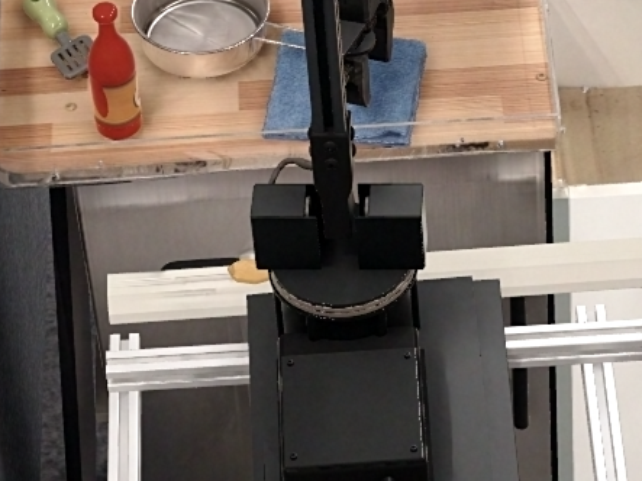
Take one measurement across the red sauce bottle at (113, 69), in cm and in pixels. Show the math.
Real span: about 3.3 cm
Edges: (88, 73), (135, 67)
Apparent span = sqrt((135 - 88)^2 + (73 - 67)^2) = 47 px
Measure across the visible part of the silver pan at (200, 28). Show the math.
Real span: about 9.9 cm
Edges: (140, 38), (269, 0)
Apparent span = sqrt((269 - 140)^2 + (38 - 0)^2) = 134 px
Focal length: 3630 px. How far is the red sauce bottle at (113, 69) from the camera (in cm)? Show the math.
Distance = focal length * real span / apparent span = 3630 * 3.3 / 47 = 254.9 cm
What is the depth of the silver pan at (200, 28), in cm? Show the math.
Distance = focal length * real span / apparent span = 3630 * 9.9 / 134 = 268.2 cm
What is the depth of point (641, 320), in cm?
240.2
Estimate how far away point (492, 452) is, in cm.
232.1
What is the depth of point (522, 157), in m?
2.58
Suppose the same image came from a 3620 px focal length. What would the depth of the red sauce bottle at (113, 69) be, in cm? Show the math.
Distance = focal length * real span / apparent span = 3620 * 3.3 / 47 = 254.2 cm
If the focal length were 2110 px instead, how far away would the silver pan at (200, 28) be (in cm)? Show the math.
Distance = focal length * real span / apparent span = 2110 * 9.9 / 134 = 155.9 cm
